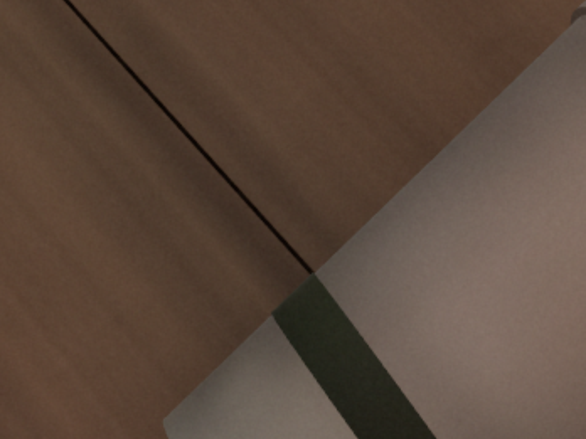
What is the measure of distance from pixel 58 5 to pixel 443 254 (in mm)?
149

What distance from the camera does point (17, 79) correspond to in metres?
0.419

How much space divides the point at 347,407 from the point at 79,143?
12.6 cm

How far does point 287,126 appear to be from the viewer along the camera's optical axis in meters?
0.408

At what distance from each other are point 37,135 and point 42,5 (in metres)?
0.033

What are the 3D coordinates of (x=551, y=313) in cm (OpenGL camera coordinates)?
(4.2, -1.5, -30.1)

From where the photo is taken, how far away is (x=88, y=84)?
41.7 centimetres

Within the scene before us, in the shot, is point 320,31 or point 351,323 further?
point 320,31

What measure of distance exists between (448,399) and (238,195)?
111mm

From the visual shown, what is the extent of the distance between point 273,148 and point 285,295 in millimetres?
34

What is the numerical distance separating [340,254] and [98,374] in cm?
7.8

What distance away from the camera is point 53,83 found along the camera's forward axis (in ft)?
1.371

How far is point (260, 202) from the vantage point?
1.315ft

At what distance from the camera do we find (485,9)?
16.38 inches

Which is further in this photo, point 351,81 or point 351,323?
point 351,81

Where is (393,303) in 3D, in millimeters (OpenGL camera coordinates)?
(17, -14, -312)

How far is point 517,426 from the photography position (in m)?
0.302

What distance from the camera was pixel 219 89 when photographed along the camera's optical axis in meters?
0.413

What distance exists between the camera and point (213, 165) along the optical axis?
41.0 centimetres

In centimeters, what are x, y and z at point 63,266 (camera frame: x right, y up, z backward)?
(-4.9, -1.0, -39.9)
